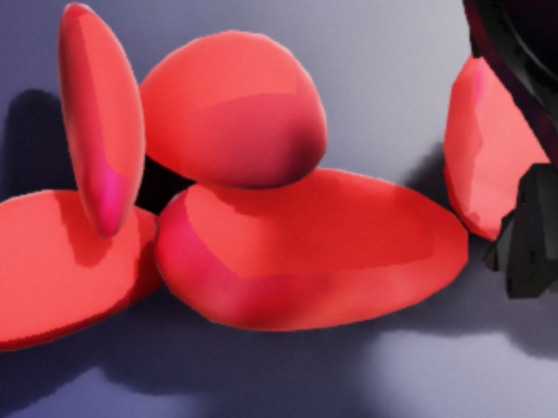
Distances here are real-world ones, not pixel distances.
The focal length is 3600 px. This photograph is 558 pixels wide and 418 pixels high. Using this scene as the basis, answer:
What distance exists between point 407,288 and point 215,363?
0.059 meters

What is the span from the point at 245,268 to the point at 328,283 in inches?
1.06

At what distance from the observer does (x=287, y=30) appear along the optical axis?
1.062 metres

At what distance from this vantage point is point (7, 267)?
99.4 cm

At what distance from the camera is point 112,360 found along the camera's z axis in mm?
1032

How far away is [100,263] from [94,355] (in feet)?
0.129

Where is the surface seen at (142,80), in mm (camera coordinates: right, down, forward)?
(-40, -38, 1056)

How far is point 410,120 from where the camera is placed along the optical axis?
1.056m

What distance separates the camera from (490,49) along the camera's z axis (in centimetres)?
83.3

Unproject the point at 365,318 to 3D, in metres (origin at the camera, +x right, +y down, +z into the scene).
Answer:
(0.025, 0.031, 1.026)

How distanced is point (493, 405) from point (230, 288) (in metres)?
0.089

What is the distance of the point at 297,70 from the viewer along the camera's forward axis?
3.318ft

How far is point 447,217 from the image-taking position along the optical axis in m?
1.038

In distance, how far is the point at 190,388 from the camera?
1.030 m

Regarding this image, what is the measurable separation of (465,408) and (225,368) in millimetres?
70

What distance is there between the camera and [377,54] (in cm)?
106.1

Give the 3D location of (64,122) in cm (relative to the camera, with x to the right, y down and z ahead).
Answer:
(-6.3, -2.5, 105.1)

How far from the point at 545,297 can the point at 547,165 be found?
19.5 centimetres
